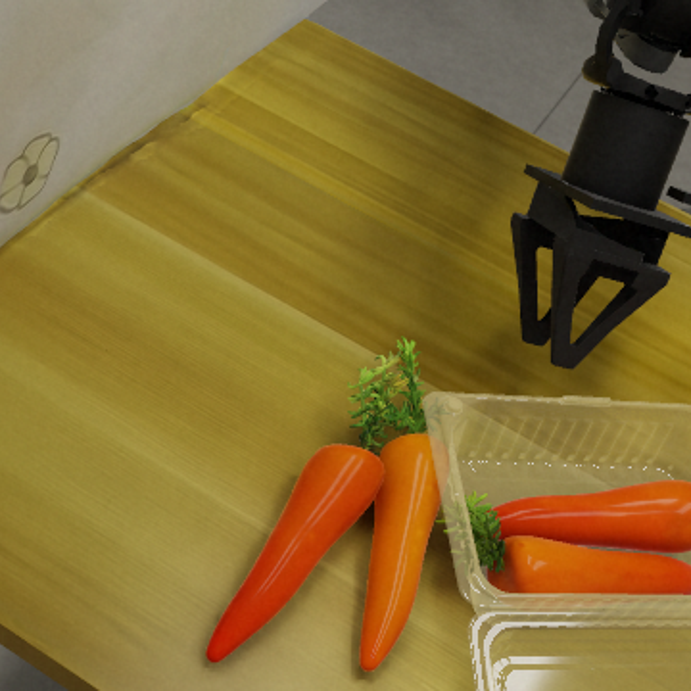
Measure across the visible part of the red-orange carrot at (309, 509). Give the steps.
Physical size ~ 3.6 cm
Edges: (289, 498), (347, 529)
Size in pixels = sqrt((347 - 289)**2 + (529 - 498)**2) = 66 px
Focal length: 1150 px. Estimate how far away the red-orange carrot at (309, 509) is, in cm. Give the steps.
Depth = focal length * physical size / size in pixels = 1150 * 3.6 / 66 = 62.7 cm
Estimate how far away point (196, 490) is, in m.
0.67
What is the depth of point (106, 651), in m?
0.59
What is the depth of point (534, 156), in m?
0.95
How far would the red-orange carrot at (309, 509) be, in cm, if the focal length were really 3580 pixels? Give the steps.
Depth = focal length * physical size / size in pixels = 3580 * 3.6 / 66 = 195.3 cm
